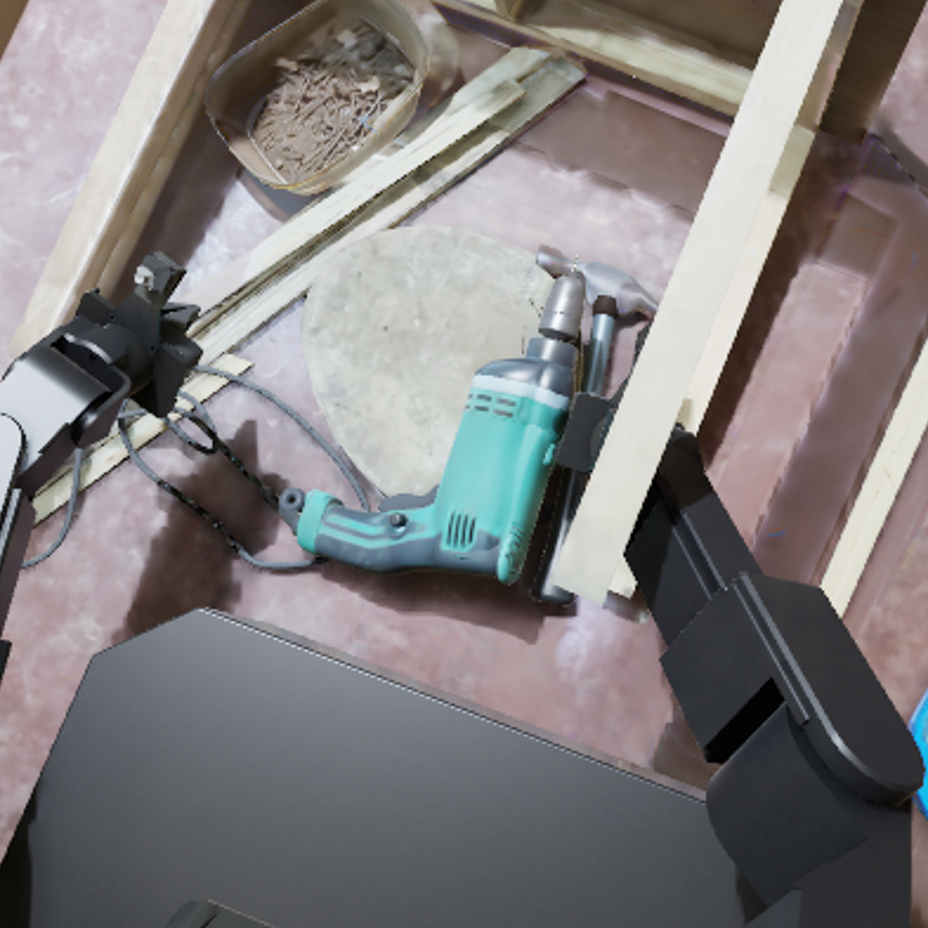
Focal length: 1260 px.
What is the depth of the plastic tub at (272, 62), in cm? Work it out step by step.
True size: about 22.0 cm
Edges: (233, 153), (419, 28)
Apparent size = sqrt((419 - 233)^2 + (153 - 28)^2) = 224 px
Depth = focal length * true size / apparent size = 1260 * 22.0 / 224 = 123.8 cm
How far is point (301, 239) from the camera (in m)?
1.24
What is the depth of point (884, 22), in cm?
101.9
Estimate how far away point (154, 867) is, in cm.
90.9
